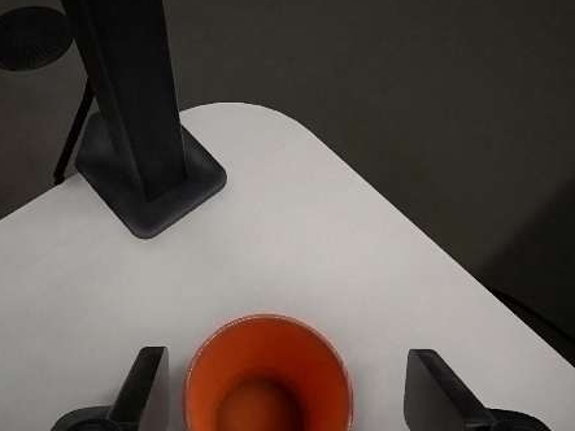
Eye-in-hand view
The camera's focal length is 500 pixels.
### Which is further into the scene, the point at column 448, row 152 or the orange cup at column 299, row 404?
point at column 448, row 152

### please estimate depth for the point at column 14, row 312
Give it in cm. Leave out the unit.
17.5

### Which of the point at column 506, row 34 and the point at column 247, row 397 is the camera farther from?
point at column 506, row 34

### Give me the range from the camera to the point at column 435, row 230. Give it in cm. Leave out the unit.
97.4

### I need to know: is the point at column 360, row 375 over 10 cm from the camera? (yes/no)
yes

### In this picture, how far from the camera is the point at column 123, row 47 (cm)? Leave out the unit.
13.1

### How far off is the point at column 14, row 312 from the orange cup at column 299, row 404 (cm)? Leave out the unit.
10.9

